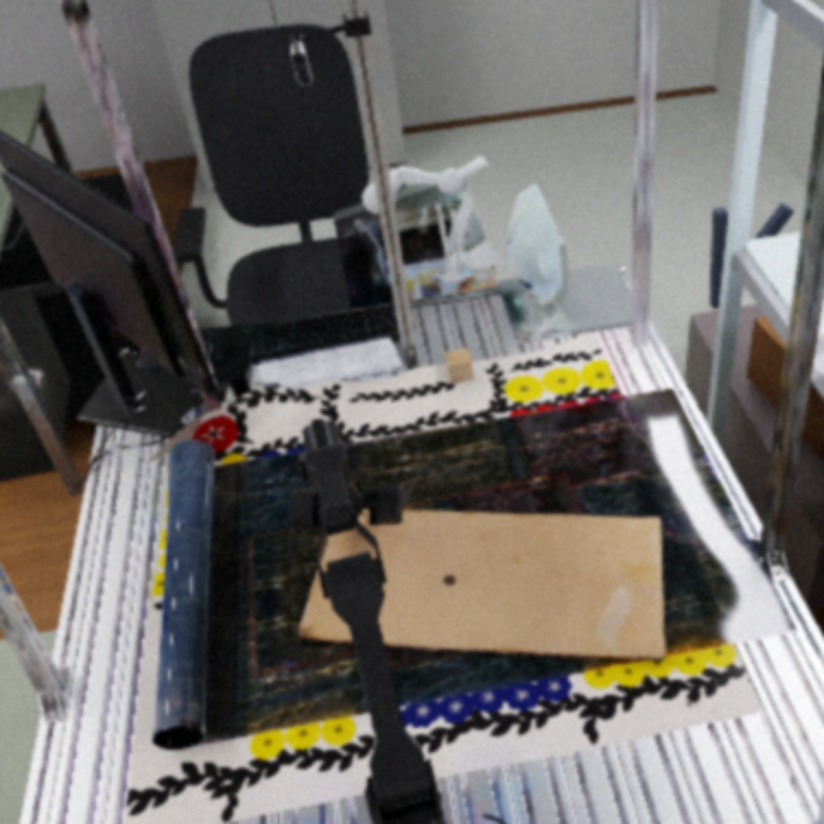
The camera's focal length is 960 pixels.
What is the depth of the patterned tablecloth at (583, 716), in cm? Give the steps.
Actual span: about 11.9 cm
Edges: (575, 673), (589, 749)
Span in the image = sqrt((589 - 575)^2 + (749 - 673)^2) = 77 px
Distance from the camera = focal length * actual span / span in the image = 960 * 11.9 / 77 = 148.4 cm
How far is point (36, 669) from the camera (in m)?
1.44
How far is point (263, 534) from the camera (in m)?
1.72
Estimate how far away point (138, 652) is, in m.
1.56
